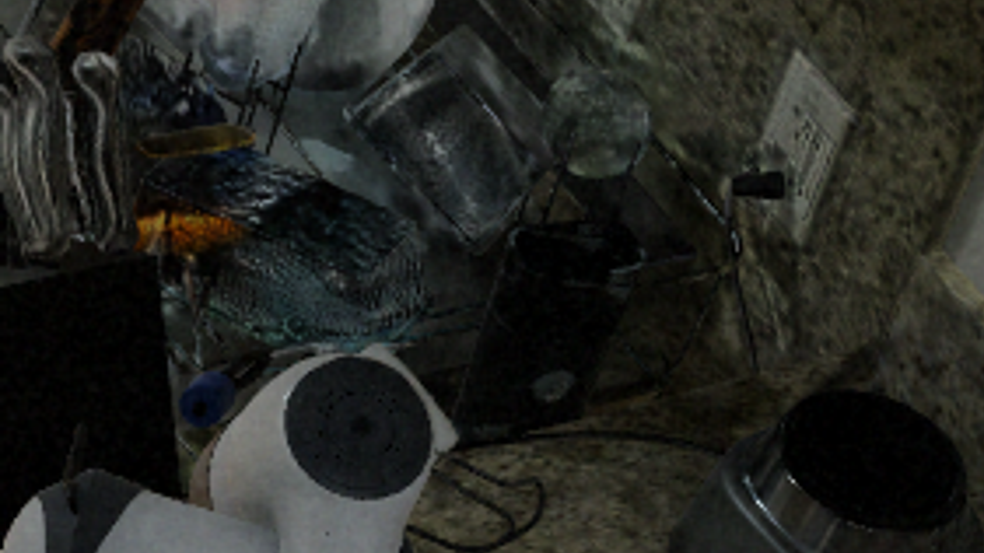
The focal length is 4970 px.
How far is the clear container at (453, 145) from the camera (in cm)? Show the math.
Real size ≈ 11.7 cm
Edges: (403, 69), (525, 198)
Size in the image = sqrt((525 - 403)^2 + (198 - 69)^2) = 178 px
Depth = focal length * real size / size in the image = 4970 * 11.7 / 178 = 326.7 cm
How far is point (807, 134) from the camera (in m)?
3.261
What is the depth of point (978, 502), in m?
3.201
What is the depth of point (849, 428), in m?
3.042
